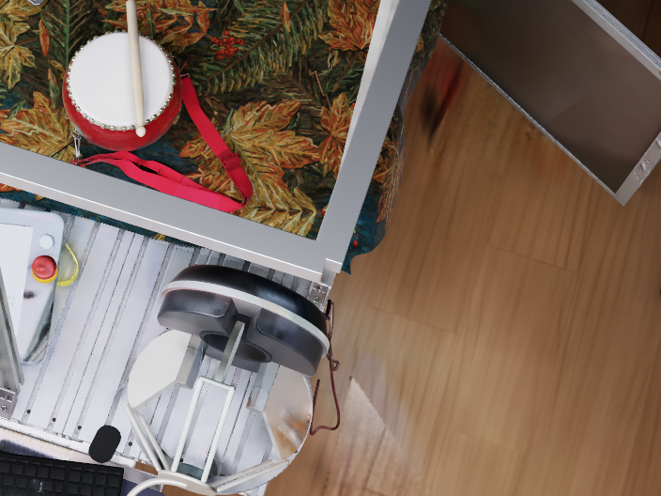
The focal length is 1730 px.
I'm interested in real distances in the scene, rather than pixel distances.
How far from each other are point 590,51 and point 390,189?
514 millimetres

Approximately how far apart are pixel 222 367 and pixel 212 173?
481mm

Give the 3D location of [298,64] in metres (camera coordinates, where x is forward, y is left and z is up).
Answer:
(2.789, 0.052, 0.295)

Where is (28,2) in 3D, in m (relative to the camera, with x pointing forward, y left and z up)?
(2.783, 0.486, 0.396)

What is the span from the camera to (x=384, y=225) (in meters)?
2.79

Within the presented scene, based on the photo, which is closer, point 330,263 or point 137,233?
point 330,263

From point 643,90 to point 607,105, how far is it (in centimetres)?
14.4

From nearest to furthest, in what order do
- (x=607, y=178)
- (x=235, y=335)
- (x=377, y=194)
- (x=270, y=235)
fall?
(x=270, y=235), (x=235, y=335), (x=377, y=194), (x=607, y=178)

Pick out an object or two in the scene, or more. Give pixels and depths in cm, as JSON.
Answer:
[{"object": "drum strap", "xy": [208, 132], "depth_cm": 273.4}, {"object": "wooden drum stick", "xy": [138, 85], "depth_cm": 261.2}]

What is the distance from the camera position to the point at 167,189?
8.847ft

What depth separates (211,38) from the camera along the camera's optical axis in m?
2.79

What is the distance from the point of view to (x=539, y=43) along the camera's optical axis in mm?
3199

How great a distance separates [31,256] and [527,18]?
107.3cm

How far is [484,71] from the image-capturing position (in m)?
3.46

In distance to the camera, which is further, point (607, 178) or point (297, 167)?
point (607, 178)

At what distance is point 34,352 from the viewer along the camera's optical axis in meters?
2.56

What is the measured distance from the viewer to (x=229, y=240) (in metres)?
1.58

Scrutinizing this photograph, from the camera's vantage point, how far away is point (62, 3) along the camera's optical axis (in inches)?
109.73
